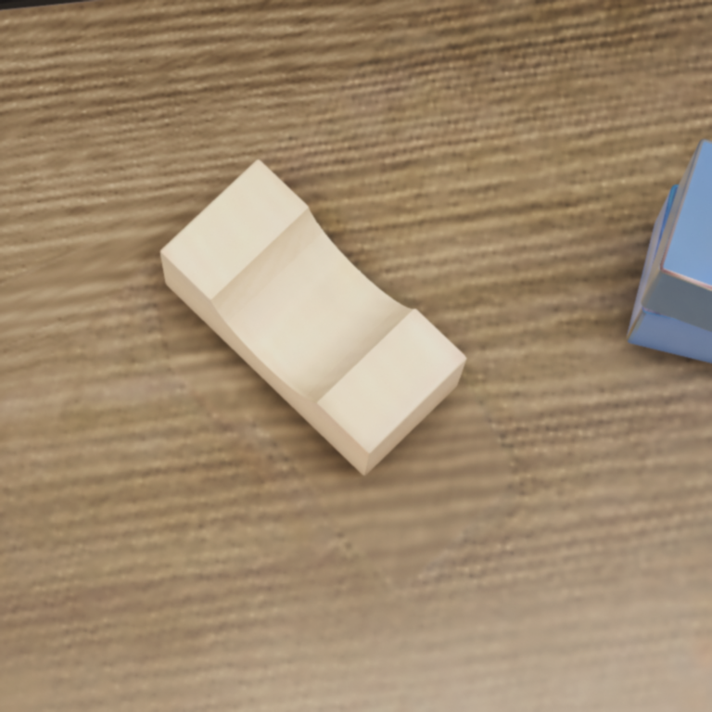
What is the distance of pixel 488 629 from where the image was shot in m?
0.567

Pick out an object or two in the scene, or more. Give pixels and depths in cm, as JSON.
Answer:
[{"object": "wooden arch block", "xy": [310, 308], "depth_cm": 56.3}]

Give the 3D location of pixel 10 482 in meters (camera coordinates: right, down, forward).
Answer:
(-0.074, 0.027, 0.572)

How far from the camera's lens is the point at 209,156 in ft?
1.933

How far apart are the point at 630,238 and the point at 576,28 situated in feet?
0.164

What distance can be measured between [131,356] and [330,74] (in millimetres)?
77

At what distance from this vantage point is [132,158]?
589 mm

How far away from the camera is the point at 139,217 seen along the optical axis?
23.06 inches

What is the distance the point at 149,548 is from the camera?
56.9 cm

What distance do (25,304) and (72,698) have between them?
0.086 metres

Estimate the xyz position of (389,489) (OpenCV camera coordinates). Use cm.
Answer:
(0.7, 2.9, 57.3)

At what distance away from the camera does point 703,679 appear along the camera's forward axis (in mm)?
565

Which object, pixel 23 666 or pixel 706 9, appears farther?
pixel 706 9

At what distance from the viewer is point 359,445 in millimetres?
545

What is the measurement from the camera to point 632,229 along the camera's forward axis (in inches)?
23.12

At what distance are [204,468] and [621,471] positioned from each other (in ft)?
0.294
